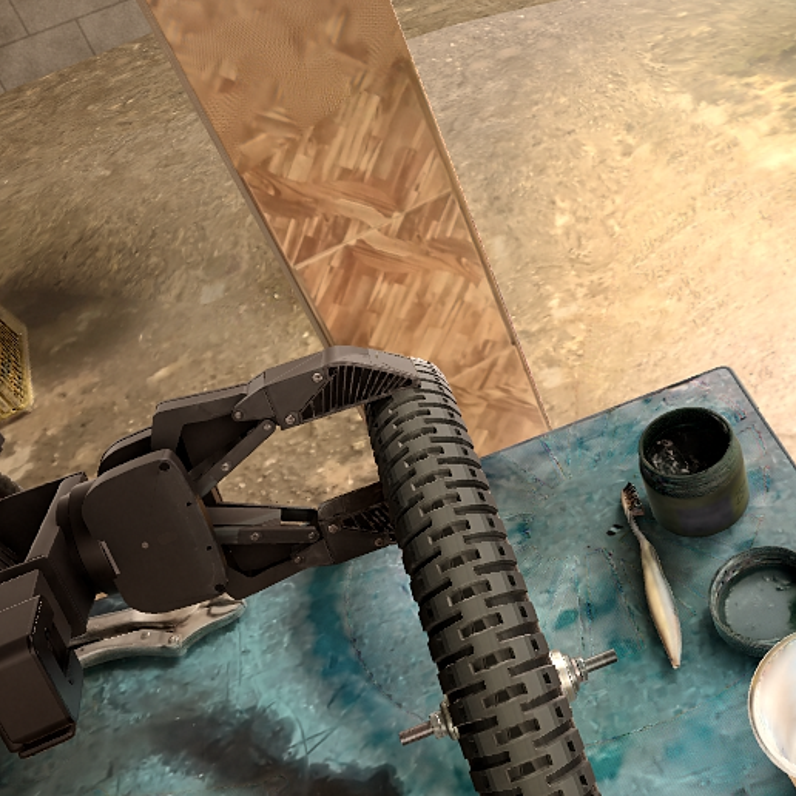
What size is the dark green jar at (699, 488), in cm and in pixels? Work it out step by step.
True span ≈ 11.2 cm
Edges: (676, 408), (712, 534)
Apparent span = √((712 - 676)² + (534 - 408)²) = 131 px
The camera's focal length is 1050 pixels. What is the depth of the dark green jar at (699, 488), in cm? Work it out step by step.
Distance from the camera = focal length · true span / apparent span = 1050 · 11.2 / 131 = 89.8 cm
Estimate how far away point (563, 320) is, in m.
2.365
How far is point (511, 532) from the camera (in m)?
0.964
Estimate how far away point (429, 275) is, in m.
1.575
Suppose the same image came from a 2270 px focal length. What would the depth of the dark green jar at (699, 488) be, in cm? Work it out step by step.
Distance from the camera = focal length · true span / apparent span = 2270 · 11.2 / 131 = 194.1 cm
